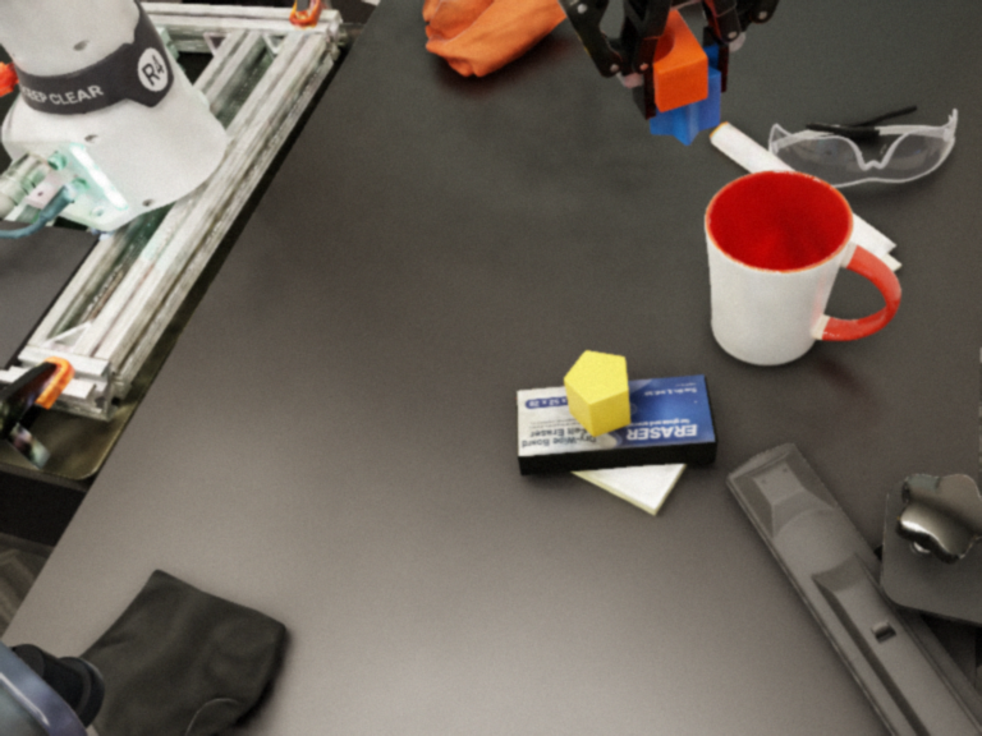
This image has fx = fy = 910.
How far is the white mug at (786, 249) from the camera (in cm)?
62.6
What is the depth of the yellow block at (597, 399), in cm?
59.2
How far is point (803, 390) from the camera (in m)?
0.622
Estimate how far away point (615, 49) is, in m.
0.518
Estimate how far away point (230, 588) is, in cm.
60.6
